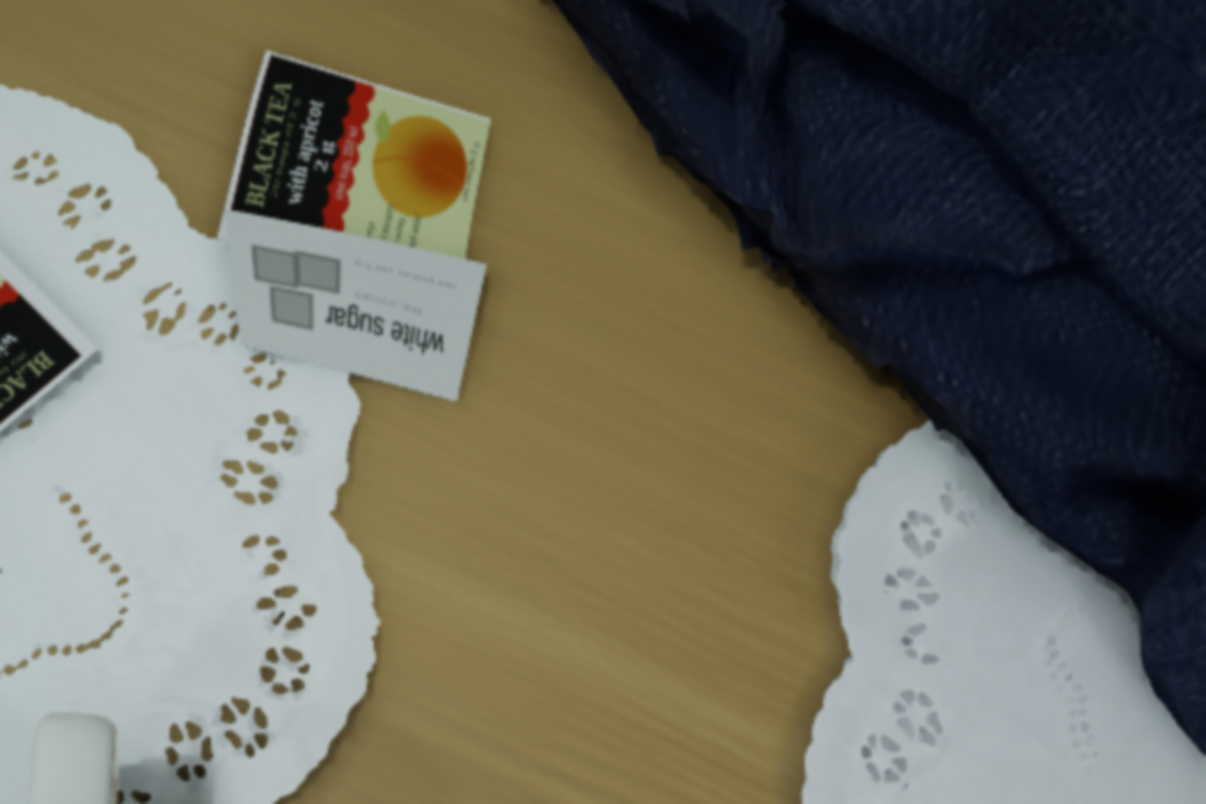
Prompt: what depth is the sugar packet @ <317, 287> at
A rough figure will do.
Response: 46 centimeters

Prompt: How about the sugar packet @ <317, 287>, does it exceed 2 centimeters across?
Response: Yes

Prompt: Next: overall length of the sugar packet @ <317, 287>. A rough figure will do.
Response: 6 centimeters

